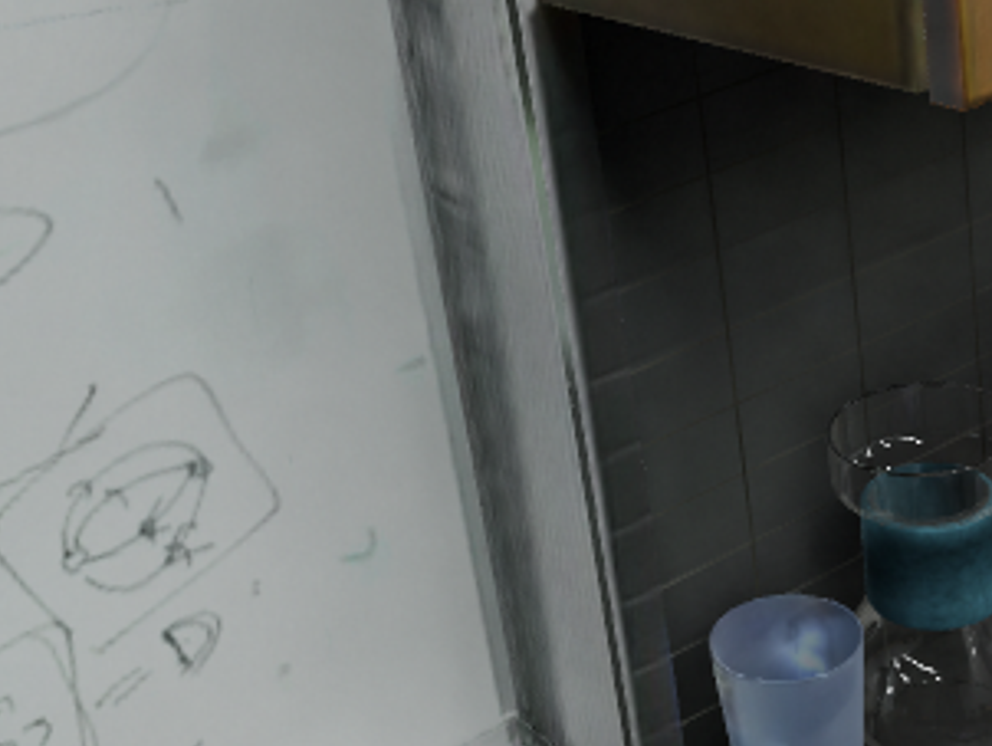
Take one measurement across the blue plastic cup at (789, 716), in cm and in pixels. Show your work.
True size ≈ 8.0 cm
Edges: (723, 716), (863, 716)
Size in pixels = 863 - 723 = 140 px
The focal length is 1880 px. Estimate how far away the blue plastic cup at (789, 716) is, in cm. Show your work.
Distance from the camera = focal length * true size / size in pixels = 1880 * 8.0 / 140 = 107.4 cm
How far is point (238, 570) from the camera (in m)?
1.126
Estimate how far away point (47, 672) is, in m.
1.074
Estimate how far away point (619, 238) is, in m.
1.035
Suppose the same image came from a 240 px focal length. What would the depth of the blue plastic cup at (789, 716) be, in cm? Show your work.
Distance from the camera = focal length * true size / size in pixels = 240 * 8.0 / 140 = 13.7 cm
